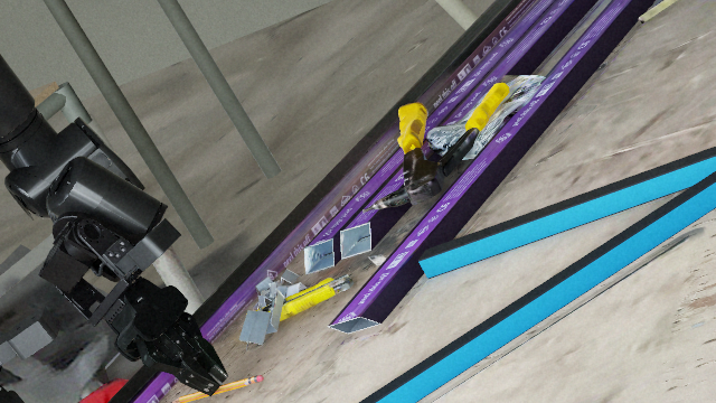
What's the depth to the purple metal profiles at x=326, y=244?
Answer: approx. 3.55 m
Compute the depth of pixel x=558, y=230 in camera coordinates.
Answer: approx. 3.12 m
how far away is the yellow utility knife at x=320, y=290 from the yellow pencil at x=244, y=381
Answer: approx. 0.22 m
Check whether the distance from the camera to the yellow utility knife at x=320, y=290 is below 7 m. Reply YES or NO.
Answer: YES
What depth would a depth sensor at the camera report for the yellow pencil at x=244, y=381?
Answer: approx. 3.19 m
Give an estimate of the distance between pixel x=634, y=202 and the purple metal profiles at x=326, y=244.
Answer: approx. 0.60 m
